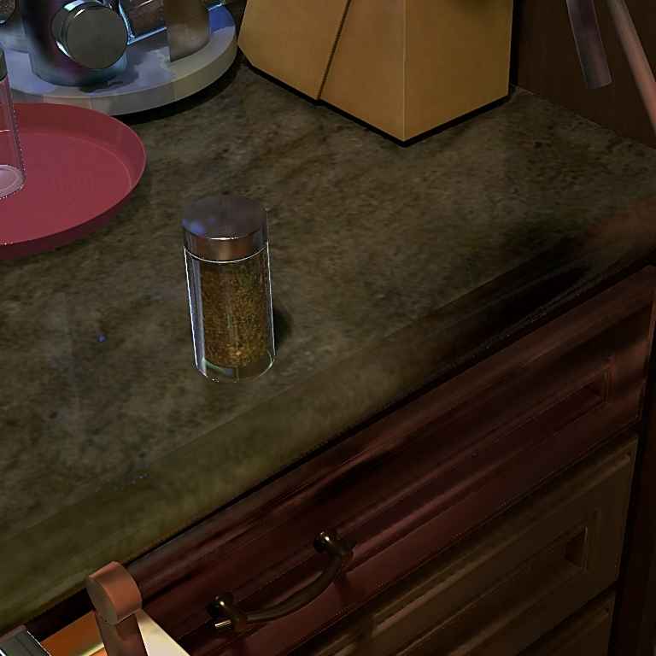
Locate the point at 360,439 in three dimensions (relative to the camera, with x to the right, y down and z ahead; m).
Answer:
(0.019, 0.065, 0.800)

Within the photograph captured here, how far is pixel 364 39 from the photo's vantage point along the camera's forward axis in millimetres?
919

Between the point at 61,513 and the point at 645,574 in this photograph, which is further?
the point at 645,574

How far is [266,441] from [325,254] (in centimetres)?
16.7

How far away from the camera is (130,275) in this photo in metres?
0.818

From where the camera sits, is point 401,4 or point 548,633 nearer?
point 401,4

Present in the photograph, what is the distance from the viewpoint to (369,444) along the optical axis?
2.616 feet

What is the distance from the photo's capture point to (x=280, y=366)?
0.743 m

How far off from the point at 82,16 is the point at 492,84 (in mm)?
286

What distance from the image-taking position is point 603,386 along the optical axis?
3.084ft

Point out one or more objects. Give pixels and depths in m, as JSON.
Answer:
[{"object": "glass container", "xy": [241, 333], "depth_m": 0.712}]

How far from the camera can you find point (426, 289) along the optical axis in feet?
2.623

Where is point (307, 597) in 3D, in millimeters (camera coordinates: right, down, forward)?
(-12, 150, 767)

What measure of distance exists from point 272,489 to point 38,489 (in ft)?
0.484

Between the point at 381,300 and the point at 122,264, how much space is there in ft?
0.526

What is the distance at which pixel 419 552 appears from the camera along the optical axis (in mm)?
877

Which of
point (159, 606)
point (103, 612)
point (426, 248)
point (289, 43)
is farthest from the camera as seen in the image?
point (289, 43)

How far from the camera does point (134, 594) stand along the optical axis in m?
0.543
